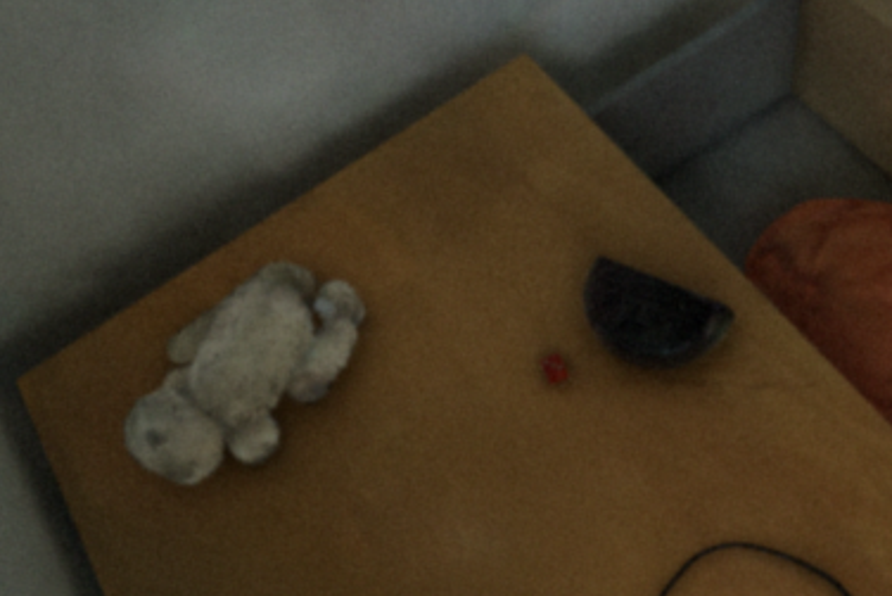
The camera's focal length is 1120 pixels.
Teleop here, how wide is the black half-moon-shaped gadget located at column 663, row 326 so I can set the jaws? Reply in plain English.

I'd say 6.1 centimeters.

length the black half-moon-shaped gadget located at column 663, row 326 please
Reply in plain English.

Approximately 9.0 centimeters.

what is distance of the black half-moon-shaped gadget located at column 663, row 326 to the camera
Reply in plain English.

Approximately 73.9 centimeters.

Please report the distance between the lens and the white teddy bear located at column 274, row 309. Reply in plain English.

It's 77.7 centimeters away.

